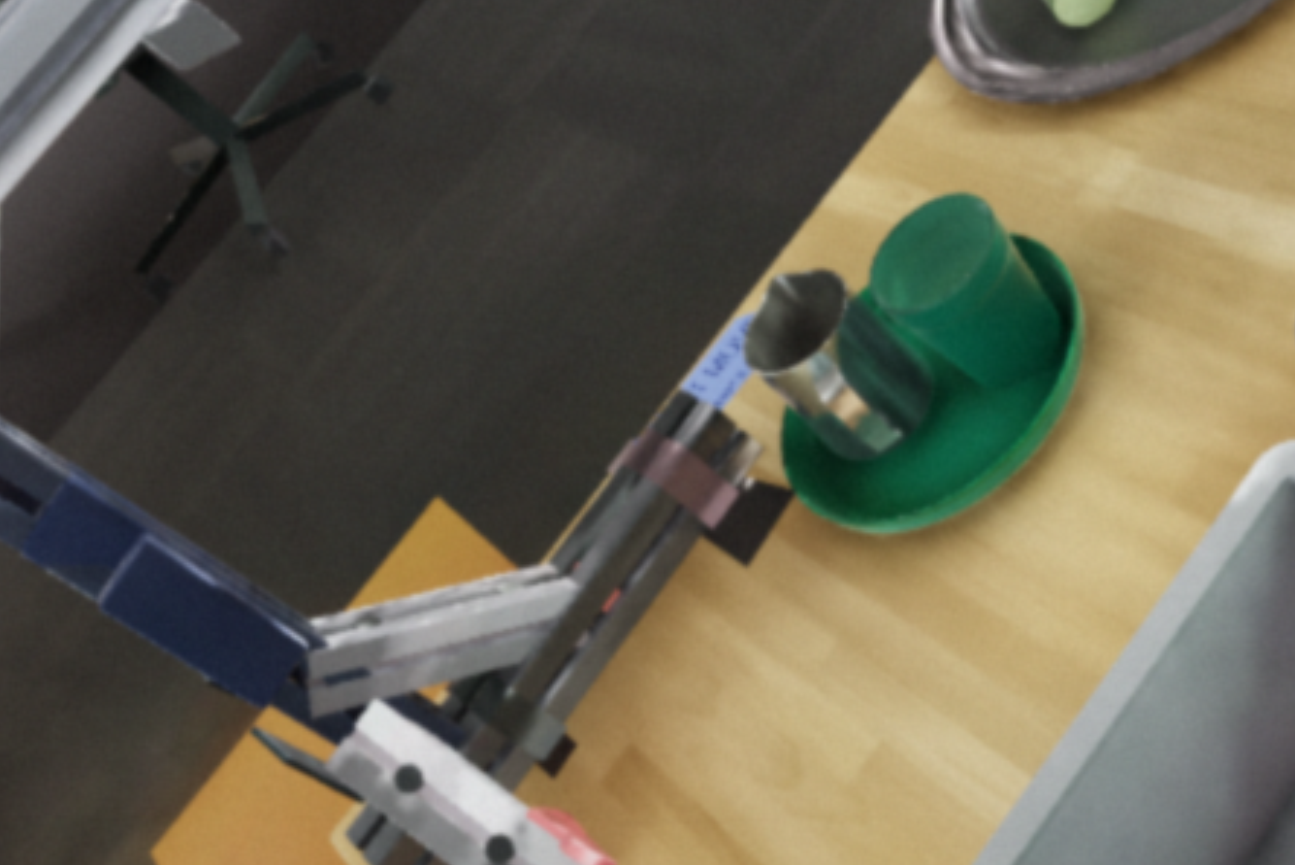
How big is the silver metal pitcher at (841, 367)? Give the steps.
Actual size ≈ 10.9 cm
Opposite edges: (765, 291), (910, 436)
Size in pixels = √((910 - 765)² + (436 - 291)²) = 205 px
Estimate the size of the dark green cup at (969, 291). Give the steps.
Actual size ≈ 10.5 cm
Opposite edges: (899, 221), (1044, 366)
Size in pixels = √((1044 - 899)² + (366 - 221)²) = 205 px
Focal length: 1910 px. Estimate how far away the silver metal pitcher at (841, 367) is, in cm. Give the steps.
Distance = focal length × actual size / size in pixels = 1910 × 10.9 / 205 = 101.6 cm
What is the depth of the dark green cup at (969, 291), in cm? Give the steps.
Distance = focal length × actual size / size in pixels = 1910 × 10.5 / 205 = 97.8 cm
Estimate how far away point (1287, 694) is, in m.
0.726
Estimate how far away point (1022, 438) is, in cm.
92.6
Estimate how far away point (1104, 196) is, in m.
1.037
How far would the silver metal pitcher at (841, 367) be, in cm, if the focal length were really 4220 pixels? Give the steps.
Distance = focal length × actual size / size in pixels = 4220 × 10.9 / 205 = 224.4 cm
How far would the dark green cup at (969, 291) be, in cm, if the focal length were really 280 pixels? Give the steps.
Distance = focal length × actual size / size in pixels = 280 × 10.5 / 205 = 14.3 cm
